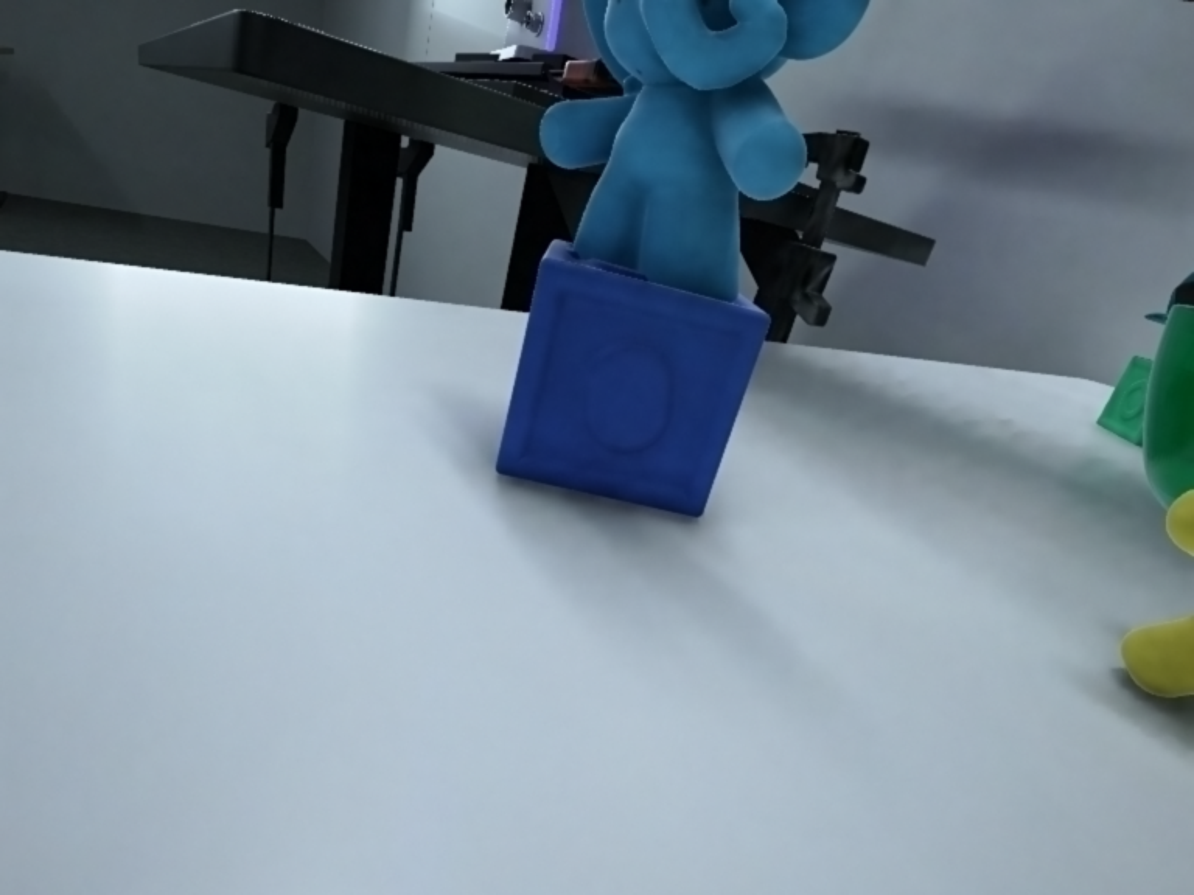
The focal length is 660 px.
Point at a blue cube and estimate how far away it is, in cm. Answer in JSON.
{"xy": [647, 383], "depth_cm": 15.3}
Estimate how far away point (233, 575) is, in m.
0.106
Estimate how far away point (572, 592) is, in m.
0.125
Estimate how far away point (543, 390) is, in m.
0.155
